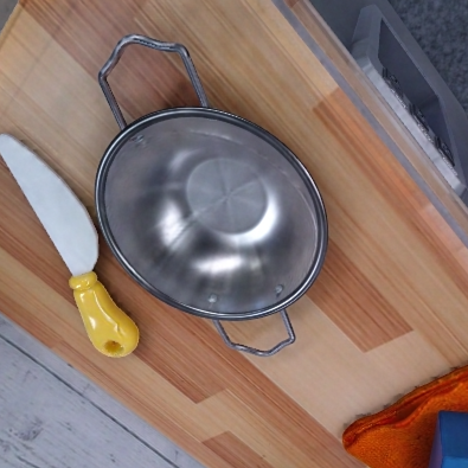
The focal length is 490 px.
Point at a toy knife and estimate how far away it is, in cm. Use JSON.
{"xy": [111, 332], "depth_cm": 26.8}
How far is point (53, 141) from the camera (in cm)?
22.3
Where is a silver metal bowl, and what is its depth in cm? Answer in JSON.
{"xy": [196, 204], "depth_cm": 22.5}
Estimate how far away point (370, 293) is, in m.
0.236
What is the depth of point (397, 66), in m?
0.443
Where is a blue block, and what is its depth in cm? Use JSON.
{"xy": [462, 456], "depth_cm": 23.4}
